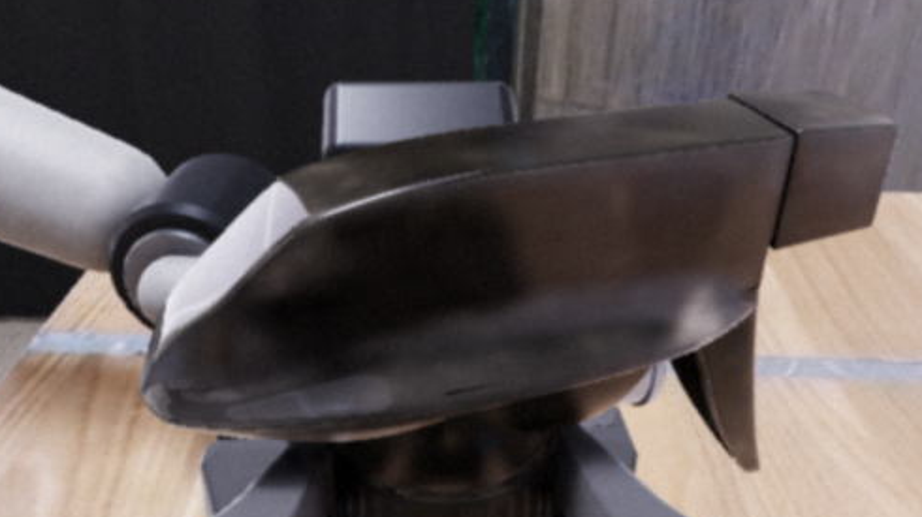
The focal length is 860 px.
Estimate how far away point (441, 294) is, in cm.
9.6
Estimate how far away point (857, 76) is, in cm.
176.9
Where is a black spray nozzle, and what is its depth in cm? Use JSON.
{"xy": [333, 318], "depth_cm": 9.4}
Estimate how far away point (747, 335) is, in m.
0.112
